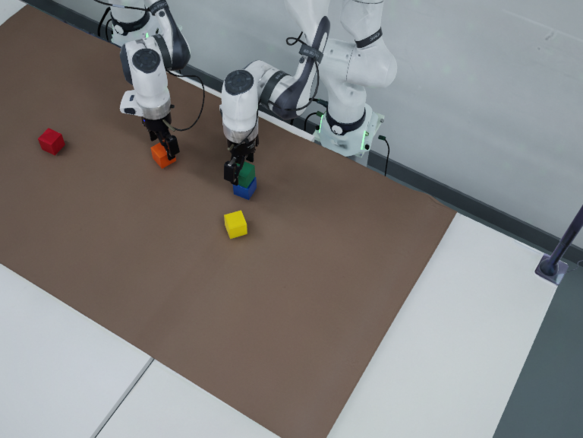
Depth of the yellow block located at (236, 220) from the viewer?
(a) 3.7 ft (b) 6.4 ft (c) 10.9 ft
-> (b) 6.4 ft
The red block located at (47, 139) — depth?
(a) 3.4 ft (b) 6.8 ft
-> (b) 6.8 ft
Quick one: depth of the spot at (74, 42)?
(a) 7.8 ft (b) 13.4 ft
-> (a) 7.8 ft
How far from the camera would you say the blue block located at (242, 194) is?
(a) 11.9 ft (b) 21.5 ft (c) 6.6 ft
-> (c) 6.6 ft
